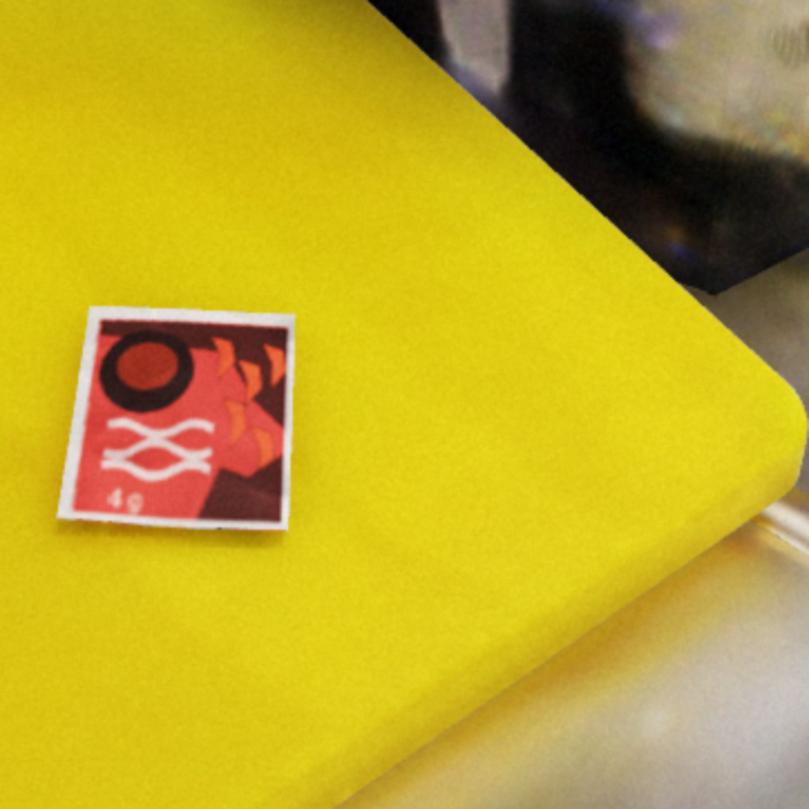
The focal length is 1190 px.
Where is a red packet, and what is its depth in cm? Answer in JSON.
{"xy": [170, 448], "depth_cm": 25.1}
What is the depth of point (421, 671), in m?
0.23
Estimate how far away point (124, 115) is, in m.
0.34
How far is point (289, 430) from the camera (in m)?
0.26
